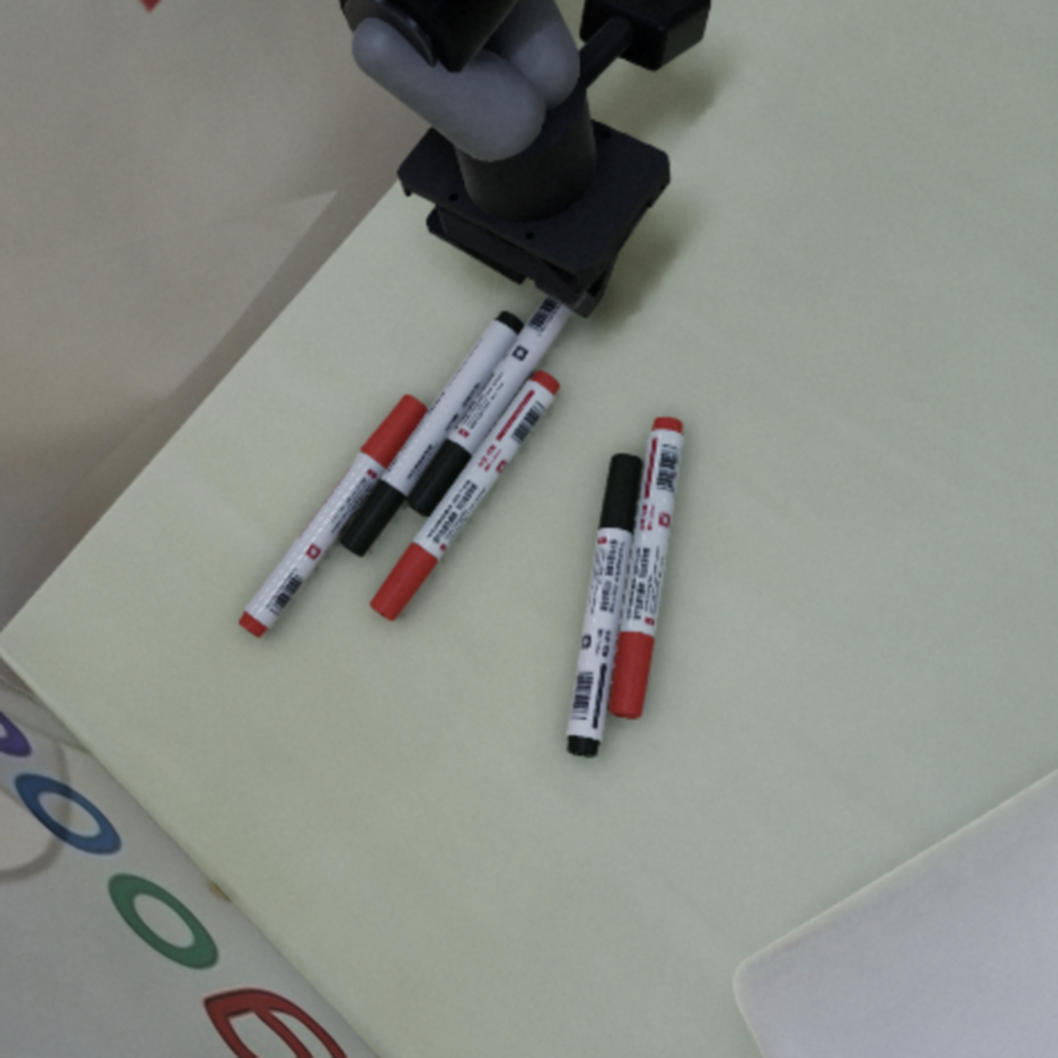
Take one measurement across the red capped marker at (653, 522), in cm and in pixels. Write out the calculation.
Physical size ~ 10.1 cm
Endpoints: (637, 631), (669, 417)
Size in pixels = sqrt((669 - 637)**2 + (631 - 417)**2) = 216 px
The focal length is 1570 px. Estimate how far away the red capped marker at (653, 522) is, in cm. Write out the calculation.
Depth = focal length * physical size / size in pixels = 1570 * 10.1 / 216 = 73.4 cm
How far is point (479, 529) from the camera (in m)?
0.747
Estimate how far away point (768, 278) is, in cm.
73.9
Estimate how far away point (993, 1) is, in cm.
74.6
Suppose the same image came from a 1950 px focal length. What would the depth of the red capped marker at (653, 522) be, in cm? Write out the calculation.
Depth = focal length * physical size / size in pixels = 1950 * 10.1 / 216 = 91.2 cm
